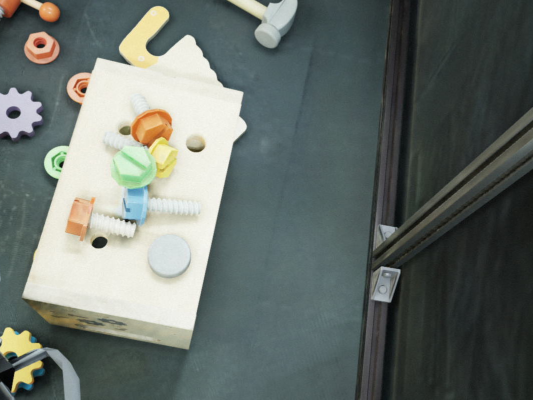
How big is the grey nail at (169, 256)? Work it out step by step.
True span ≈ 3.3 cm
Opposite edges: (169, 234), (169, 278)
Span in pixels = 278 − 234 = 44 px
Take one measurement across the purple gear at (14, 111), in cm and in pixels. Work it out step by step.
True span ≈ 5.5 cm
Opposite edges: (14, 87), (14, 141)
Span in pixels = 141 − 87 = 54 px
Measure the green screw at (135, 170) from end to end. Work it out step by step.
True span ≈ 3.5 cm
Opposite edges: (118, 151), (148, 184)
Span in pixels = √((148 − 118)² + (184 − 151)²) = 45 px
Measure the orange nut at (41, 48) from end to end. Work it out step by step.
True span ≈ 3.1 cm
Opposite edges: (35, 63), (48, 35)
Span in pixels = √((48 − 35)² + (63 − 35)²) = 31 px
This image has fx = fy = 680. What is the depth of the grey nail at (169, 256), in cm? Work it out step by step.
Depth = focal length × true span / span in pixels = 680 × 3.3 / 44 = 51.0 cm
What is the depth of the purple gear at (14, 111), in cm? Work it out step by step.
Depth = focal length × true span / span in pixels = 680 × 5.5 / 54 = 69.3 cm
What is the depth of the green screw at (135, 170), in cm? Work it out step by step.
Depth = focal length × true span / span in pixels = 680 × 3.5 / 45 = 52.9 cm
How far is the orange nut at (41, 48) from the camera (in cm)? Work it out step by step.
Depth = focal length × true span / span in pixels = 680 × 3.1 / 31 = 68.0 cm
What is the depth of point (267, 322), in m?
0.647
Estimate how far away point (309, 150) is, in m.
0.713
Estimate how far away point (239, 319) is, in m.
0.643
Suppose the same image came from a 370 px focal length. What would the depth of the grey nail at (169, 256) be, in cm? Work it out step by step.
Depth = focal length × true span / span in pixels = 370 × 3.3 / 44 = 27.8 cm
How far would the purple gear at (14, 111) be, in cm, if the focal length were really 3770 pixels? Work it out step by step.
Depth = focal length × true span / span in pixels = 3770 × 5.5 / 54 = 384.0 cm
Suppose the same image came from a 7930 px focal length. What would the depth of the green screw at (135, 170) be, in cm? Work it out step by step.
Depth = focal length × true span / span in pixels = 7930 × 3.5 / 45 = 616.8 cm
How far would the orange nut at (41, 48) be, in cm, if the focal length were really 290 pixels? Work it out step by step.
Depth = focal length × true span / span in pixels = 290 × 3.1 / 31 = 29.0 cm
